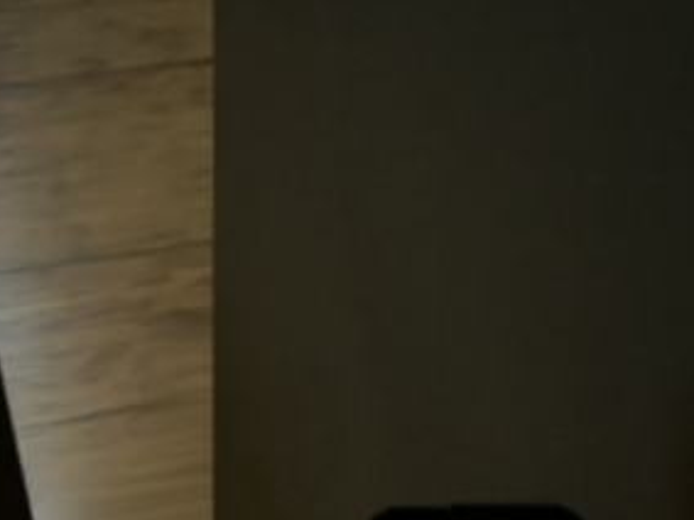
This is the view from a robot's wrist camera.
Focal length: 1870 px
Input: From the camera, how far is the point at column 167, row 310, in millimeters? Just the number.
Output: 1189
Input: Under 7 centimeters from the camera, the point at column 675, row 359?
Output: nope
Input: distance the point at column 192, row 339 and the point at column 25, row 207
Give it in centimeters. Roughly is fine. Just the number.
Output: 16
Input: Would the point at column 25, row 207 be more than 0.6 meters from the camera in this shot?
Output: yep
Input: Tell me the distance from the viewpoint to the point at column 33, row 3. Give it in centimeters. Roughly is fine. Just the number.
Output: 101
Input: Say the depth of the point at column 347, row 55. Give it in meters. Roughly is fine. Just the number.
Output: 0.15
